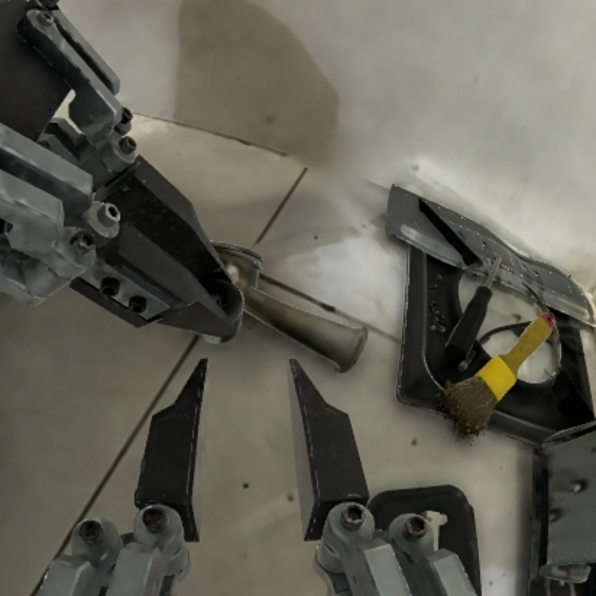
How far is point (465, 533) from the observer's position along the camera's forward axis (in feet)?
0.684

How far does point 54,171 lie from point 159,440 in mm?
65

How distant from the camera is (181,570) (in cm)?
7.4

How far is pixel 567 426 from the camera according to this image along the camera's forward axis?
28.4cm

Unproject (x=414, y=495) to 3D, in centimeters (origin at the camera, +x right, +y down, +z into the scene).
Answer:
(7.4, 11.7, 21.9)

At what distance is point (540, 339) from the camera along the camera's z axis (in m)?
0.312

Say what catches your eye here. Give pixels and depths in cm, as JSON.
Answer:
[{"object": "grey metal fitting", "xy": [350, 340], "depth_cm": 24.8}, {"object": "grey metal sheet", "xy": [548, 285], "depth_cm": 37.0}, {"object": "black square tray", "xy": [428, 359], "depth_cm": 28.8}, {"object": "black handled screwdriver", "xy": [482, 298], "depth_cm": 31.6}]

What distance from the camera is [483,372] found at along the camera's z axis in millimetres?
272

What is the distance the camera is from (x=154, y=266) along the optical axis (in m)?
0.098

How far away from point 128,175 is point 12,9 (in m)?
0.064

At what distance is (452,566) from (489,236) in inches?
15.46

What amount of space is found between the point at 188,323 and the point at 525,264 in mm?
387

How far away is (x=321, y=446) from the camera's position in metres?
0.093

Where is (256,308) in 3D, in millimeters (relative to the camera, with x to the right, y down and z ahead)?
(-26, 7, 249)

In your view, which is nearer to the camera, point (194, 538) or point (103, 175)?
point (194, 538)

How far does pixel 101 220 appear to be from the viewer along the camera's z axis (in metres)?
0.082

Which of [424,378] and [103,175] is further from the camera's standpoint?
[424,378]

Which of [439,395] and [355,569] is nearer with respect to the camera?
[355,569]
